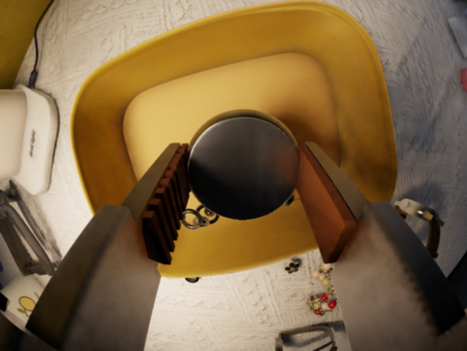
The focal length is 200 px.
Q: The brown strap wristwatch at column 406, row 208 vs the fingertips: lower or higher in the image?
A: The brown strap wristwatch at column 406, row 208 is lower in the image.
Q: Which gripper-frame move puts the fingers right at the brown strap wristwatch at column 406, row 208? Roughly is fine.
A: Move 13 centimeters to the right, 5 centimeters down and 2 centimeters forward.
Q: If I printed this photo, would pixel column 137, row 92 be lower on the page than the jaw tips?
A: No.
